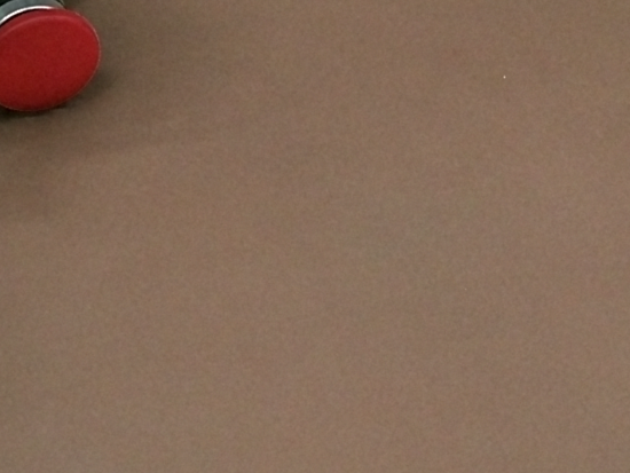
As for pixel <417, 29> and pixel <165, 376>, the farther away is pixel <417, 29>.
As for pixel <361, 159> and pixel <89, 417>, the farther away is pixel <361, 159>.
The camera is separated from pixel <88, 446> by 0.403m.
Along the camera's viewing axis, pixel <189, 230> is 0.451m out.
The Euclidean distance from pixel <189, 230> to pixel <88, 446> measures 0.079m.
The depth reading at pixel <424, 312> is 0.441m.
